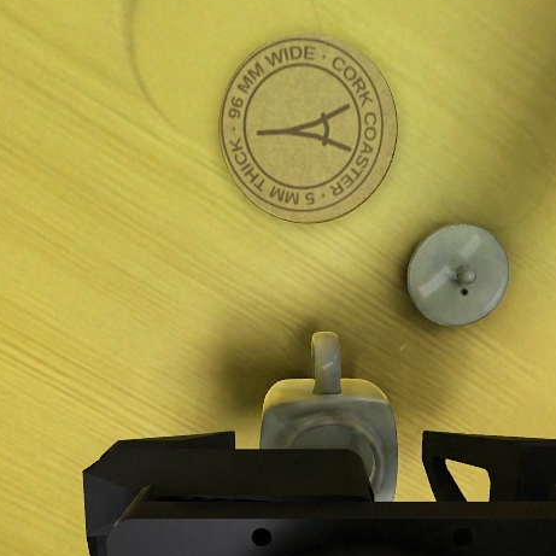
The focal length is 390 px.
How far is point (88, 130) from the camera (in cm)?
20.9
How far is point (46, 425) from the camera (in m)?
0.234
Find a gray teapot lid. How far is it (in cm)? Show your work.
Position in the image: (443, 288)
Endpoints: (421, 312), (495, 237)
Apparent span = √((495 - 421)² + (312 - 237)²) = 105 px
Physical span ≈ 5.5 cm
Depth = focal length · physical span / apparent span = 390 · 5.5 / 105 = 20.4 cm
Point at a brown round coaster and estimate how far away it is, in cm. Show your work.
Position in the image: (325, 130)
Endpoints: (242, 61), (373, 192)
Apparent span = √((373 - 242)² + (192 - 61)²) = 185 px
Physical span ≈ 9.4 cm
Depth = focal length · physical span / apparent span = 390 · 9.4 / 185 = 19.8 cm
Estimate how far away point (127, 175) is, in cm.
21.3
